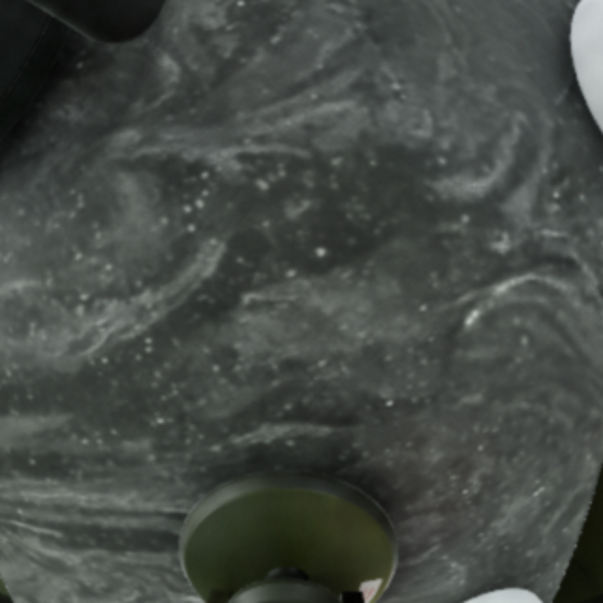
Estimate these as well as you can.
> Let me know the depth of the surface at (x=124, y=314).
approx. 13.4 centimetres
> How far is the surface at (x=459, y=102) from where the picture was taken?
approx. 12.6 centimetres
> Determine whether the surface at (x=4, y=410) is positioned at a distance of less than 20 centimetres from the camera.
yep
